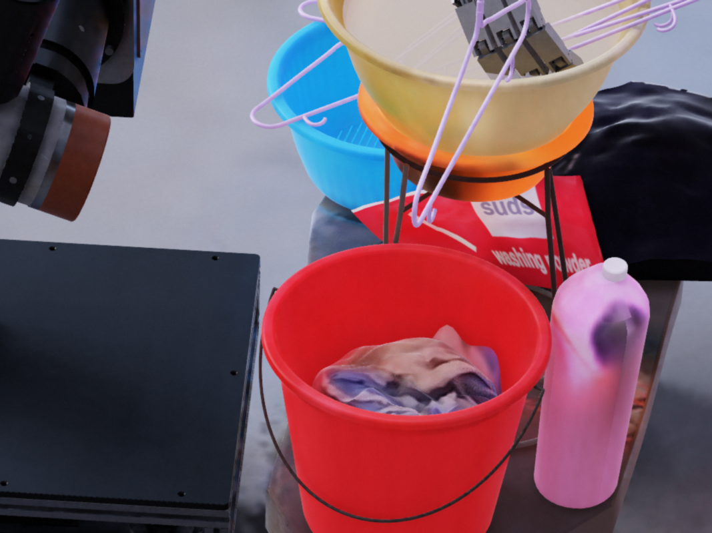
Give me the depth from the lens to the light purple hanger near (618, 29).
approx. 402 cm
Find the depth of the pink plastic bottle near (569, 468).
approx. 416 cm
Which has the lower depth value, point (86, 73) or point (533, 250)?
point (86, 73)
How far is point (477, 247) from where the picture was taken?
approx. 453 cm
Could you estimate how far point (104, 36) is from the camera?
approx. 385 cm
